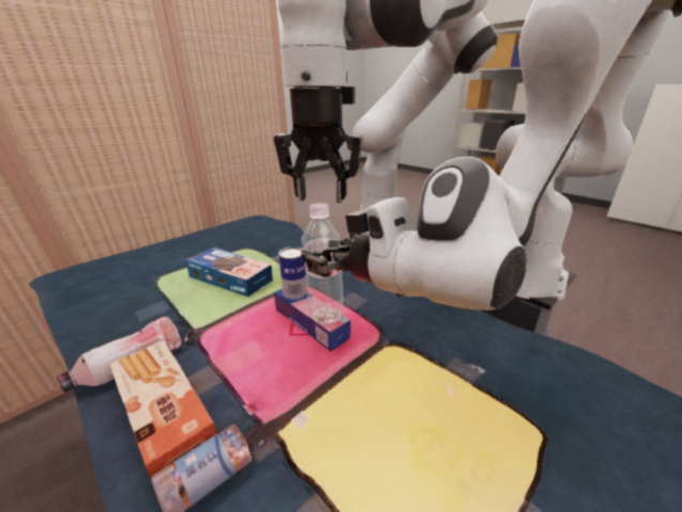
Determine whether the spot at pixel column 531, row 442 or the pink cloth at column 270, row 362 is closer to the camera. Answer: Of the spot at pixel column 531, row 442 and the pink cloth at column 270, row 362, nearest the camera position is the spot at pixel column 531, row 442.
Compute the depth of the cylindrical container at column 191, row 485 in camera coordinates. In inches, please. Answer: The cylindrical container at column 191, row 485 appears at a camera distance of 15.2 inches.
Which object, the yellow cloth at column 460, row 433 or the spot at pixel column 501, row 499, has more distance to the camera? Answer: Comparing the spot at pixel column 501, row 499 and the yellow cloth at column 460, row 433, the more distant object is the yellow cloth at column 460, row 433.
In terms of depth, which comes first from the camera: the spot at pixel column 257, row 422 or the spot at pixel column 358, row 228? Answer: Measured from the camera, the closer of the spot at pixel column 257, row 422 and the spot at pixel column 358, row 228 is the spot at pixel column 358, row 228.
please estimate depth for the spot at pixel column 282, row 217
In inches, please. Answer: From the lens, the spot at pixel column 282, row 217 is about 71.1 inches away.
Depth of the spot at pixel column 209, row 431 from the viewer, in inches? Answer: From the viewpoint of this photo, the spot at pixel column 209, row 431 is 17.6 inches away.
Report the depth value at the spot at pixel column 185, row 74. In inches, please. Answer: The estimated depth of the spot at pixel column 185, row 74 from the camera is 48.7 inches.
